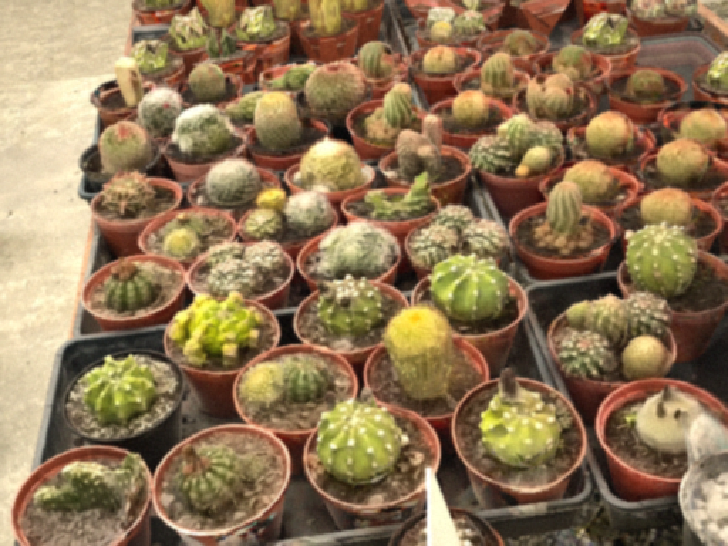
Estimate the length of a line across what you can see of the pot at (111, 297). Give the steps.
Actual size ≈ 9.9 cm
Opposite edges: (81, 298), (186, 285)
Size in the image = √((186 - 81)² + (298 - 285)²) = 106 px
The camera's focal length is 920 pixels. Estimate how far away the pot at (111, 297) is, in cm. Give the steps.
Distance = focal length × actual size / size in the image = 920 × 9.9 / 106 = 85.9 cm
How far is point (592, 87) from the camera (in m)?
1.151
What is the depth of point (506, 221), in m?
1.030
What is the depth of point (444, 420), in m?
0.707
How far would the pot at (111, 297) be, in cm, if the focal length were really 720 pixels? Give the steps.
Distance = focal length × actual size / size in the image = 720 × 9.9 / 106 = 67.2 cm
